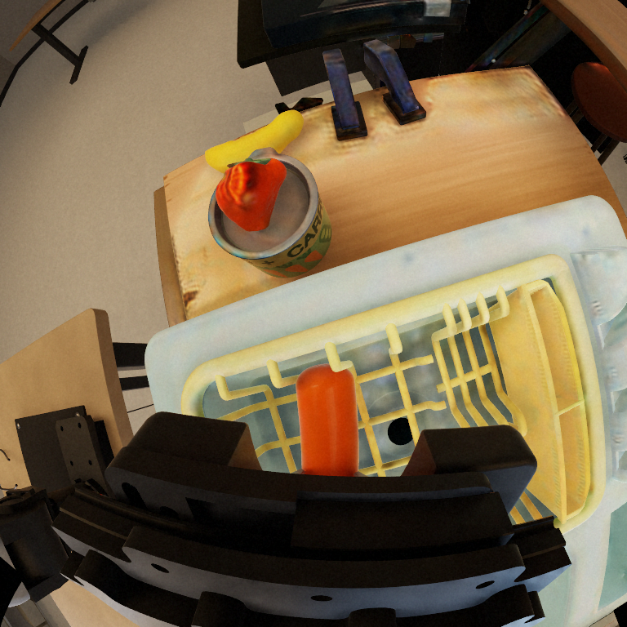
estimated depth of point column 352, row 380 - 13.8 cm
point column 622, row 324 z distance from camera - 9.2 cm
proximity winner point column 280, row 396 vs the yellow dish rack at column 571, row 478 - The yellow dish rack at column 571, row 478
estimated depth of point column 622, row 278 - 8.5 cm
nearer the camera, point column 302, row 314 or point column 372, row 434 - Point column 302, row 314
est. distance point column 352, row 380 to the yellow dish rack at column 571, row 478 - 12.2 cm
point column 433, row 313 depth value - 11.4 cm
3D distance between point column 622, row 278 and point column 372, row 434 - 14.6 cm
